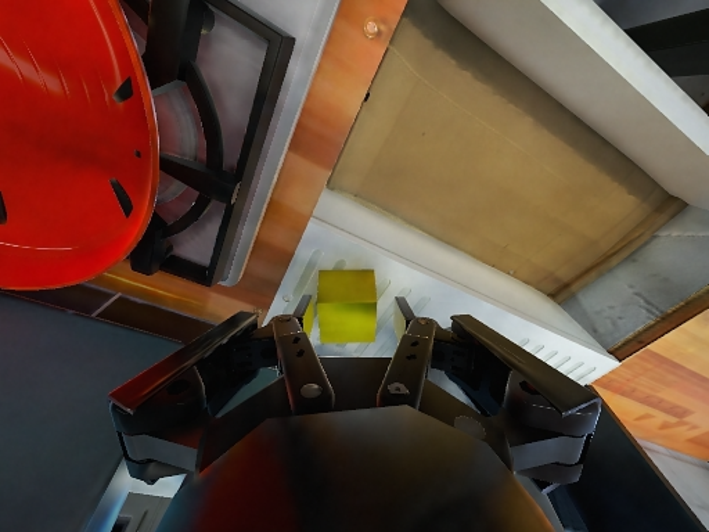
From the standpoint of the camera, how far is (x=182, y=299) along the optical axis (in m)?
0.198

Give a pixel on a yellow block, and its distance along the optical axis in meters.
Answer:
(349, 297), 0.171 meters

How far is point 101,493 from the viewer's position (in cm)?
9.4

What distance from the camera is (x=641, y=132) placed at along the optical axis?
17.9 cm

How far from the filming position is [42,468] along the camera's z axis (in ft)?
0.303

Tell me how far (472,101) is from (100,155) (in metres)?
0.241

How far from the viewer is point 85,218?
0.414 feet

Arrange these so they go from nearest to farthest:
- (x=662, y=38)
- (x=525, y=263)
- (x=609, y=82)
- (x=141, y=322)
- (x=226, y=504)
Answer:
(x=226, y=504)
(x=609, y=82)
(x=141, y=322)
(x=525, y=263)
(x=662, y=38)

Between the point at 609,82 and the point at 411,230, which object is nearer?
the point at 609,82

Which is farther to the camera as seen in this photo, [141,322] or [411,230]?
[411,230]

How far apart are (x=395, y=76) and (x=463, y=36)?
5.3 centimetres

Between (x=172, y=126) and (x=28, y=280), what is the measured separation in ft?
0.345

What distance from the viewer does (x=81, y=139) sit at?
0.107m

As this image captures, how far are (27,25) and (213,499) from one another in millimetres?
156

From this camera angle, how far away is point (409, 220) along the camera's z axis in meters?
0.266

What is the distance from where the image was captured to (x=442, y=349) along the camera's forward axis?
12.0 centimetres

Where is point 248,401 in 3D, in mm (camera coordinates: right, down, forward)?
(-32, 41, 78)

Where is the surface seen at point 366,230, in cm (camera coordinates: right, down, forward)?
(0.9, -2.8, 20.7)
